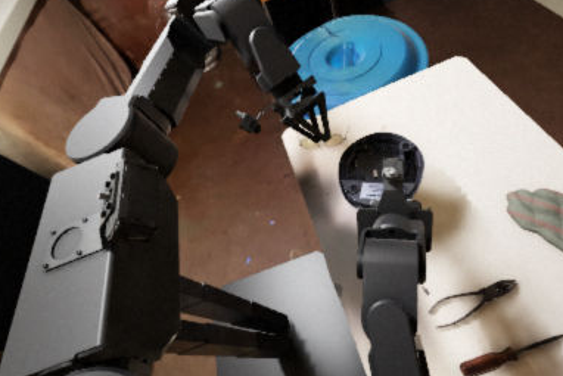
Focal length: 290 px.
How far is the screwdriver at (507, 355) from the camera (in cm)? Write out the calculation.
Actual span ≈ 18.0 cm
Opposite edges: (461, 371), (559, 338)
Span in pixels = √((559 - 461)² + (371 - 338)²) = 103 px
Distance = focal length · actual span / span in pixels = 290 · 18.0 / 103 = 50.7 cm
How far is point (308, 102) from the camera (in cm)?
45.8
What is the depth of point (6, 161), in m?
1.220
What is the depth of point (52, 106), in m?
1.468
